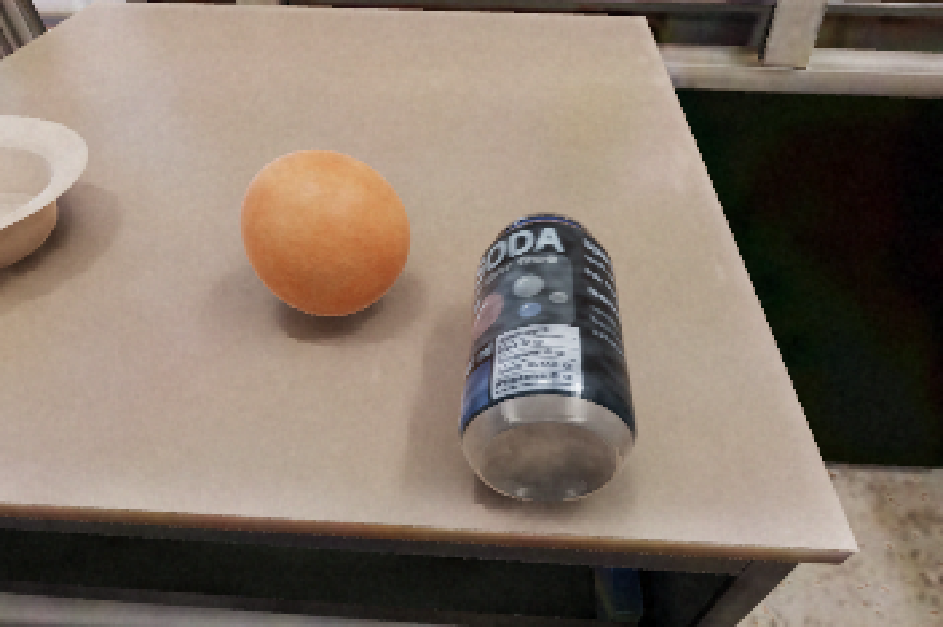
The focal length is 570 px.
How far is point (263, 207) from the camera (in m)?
0.249
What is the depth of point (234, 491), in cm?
23.4
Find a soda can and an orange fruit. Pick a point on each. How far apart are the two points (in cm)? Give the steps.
Soda can: pixel (577, 379), depth ≈ 18.9 cm
Orange fruit: pixel (349, 237), depth ≈ 25.2 cm
Offset across the image ≈ 11.0 cm
Depth offset = 25.2 - 18.9 = 6.3 cm
Total distance = √(offset across the image² + depth offset²) = √(11.0² + 6.3²) = 12.7 cm
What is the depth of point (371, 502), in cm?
23.1
